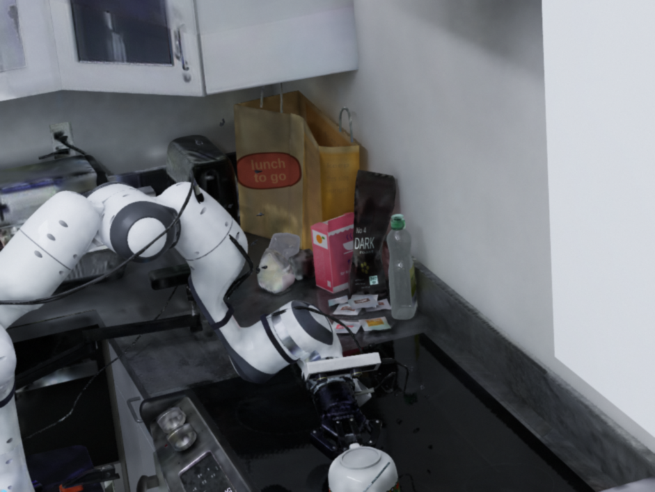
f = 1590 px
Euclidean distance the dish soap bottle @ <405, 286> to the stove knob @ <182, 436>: 0.6 m
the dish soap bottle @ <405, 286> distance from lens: 3.4 m
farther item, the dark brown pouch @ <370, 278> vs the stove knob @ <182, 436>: the dark brown pouch
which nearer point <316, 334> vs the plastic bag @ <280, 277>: point <316, 334>
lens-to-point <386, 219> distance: 3.5 m
